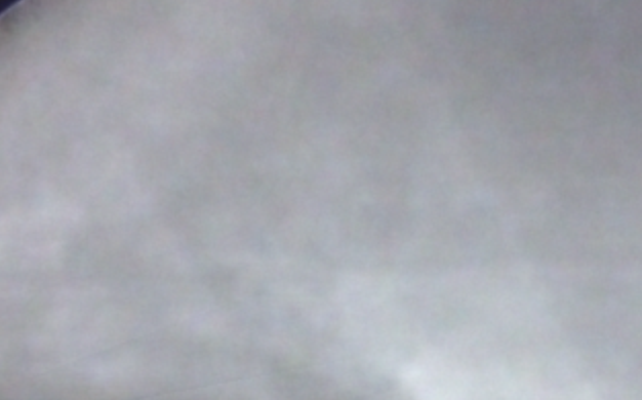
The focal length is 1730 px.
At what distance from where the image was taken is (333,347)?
119mm

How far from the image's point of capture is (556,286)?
11.7 cm

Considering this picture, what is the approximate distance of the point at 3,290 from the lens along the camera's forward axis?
0.392ft

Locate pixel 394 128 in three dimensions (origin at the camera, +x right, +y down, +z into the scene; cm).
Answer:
(0.5, -0.5, 11.6)

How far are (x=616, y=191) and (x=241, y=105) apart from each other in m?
0.026

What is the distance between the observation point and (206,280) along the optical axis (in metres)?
0.118

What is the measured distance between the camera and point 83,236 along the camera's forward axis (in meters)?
0.118

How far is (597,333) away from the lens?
11.8 centimetres

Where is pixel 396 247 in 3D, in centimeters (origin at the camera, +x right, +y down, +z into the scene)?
(0.5, 0.3, 11.7)

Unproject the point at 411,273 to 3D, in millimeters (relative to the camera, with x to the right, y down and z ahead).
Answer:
(6, 5, 118)

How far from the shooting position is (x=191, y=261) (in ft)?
0.388

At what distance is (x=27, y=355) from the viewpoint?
0.120 metres

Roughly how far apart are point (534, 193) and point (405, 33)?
0.045 feet

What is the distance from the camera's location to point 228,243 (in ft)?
0.387
